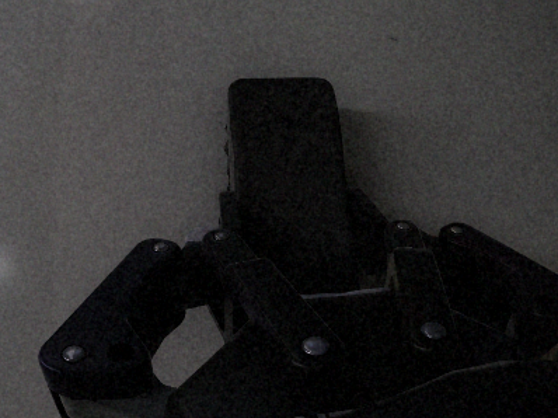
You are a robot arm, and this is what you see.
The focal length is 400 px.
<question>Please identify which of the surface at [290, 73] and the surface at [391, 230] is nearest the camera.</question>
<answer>Should be the surface at [391, 230].</answer>
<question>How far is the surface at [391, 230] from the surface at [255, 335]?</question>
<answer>0.063 m</answer>
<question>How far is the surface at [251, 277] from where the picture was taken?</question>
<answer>Estimated at 0.097 m.</answer>
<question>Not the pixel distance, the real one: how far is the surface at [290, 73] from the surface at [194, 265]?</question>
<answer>Close to 0.132 m.</answer>
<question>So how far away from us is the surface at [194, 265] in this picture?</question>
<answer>The camera is 0.117 m from the surface at [194, 265].</answer>
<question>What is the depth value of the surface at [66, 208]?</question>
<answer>The camera is 0.174 m from the surface at [66, 208].</answer>
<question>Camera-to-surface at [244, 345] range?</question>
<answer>0.085 m from the camera.</answer>
